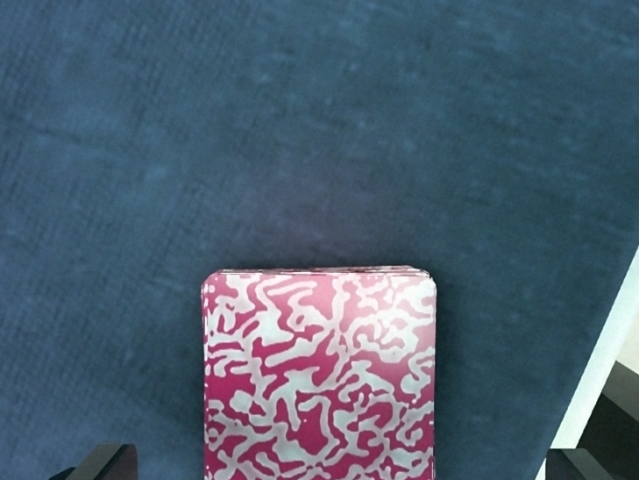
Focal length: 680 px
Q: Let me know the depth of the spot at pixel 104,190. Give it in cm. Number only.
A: 18.9
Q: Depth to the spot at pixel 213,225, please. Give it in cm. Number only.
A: 18.9
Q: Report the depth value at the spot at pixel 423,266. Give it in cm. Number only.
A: 18.8
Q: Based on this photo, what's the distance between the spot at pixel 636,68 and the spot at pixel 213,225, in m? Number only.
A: 0.123
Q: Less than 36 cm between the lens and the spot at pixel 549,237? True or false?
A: True
